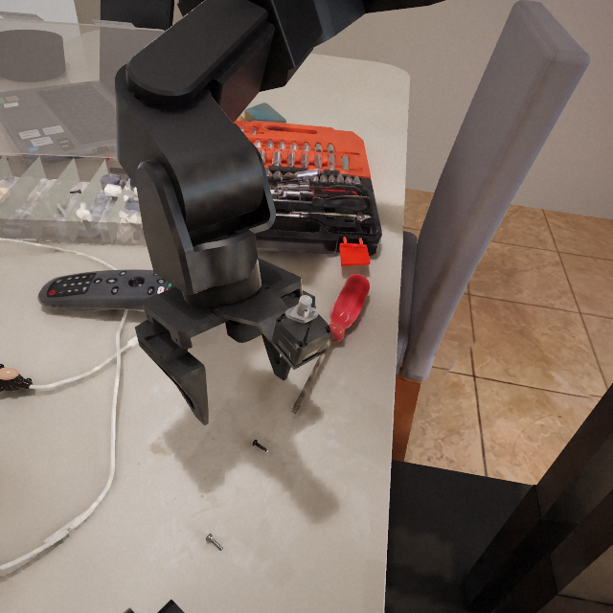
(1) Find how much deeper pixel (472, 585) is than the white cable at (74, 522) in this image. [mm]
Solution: 493 millimetres
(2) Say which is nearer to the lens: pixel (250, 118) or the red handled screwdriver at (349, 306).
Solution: The red handled screwdriver at (349, 306)
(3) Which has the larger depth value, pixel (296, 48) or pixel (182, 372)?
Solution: Pixel (296, 48)
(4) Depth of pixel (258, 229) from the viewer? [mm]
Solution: 329 millimetres
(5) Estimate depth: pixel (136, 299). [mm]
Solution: 522 millimetres
